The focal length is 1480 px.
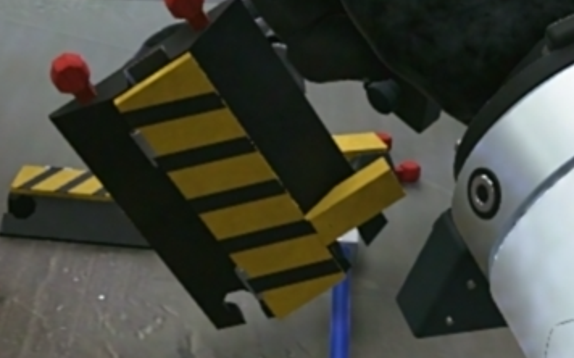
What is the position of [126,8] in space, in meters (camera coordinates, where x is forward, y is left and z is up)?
(1.351, 0.147, 0.156)

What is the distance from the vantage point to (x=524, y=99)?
34.5cm

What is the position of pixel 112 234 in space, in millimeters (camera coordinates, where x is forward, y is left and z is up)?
(918, 109, -35)

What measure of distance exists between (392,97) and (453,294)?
0.967ft

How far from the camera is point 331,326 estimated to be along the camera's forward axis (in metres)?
0.819

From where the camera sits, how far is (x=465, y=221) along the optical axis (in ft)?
1.191

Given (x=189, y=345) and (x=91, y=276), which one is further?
(x=91, y=276)

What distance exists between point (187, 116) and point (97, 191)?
15.01 inches

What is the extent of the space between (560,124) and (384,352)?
49.5 centimetres

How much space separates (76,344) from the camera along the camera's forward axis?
0.810 m

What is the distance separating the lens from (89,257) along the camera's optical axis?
90.5cm

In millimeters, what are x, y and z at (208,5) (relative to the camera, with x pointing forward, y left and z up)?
(1372, 73, 161)

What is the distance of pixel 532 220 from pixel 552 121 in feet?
0.076

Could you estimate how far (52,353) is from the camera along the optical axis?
2.624 ft

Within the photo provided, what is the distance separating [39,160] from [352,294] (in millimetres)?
274

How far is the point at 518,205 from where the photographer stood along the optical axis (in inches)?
13.44

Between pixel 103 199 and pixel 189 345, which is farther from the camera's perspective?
pixel 103 199

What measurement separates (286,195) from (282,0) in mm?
174

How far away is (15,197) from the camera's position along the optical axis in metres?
0.935

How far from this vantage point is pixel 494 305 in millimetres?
419
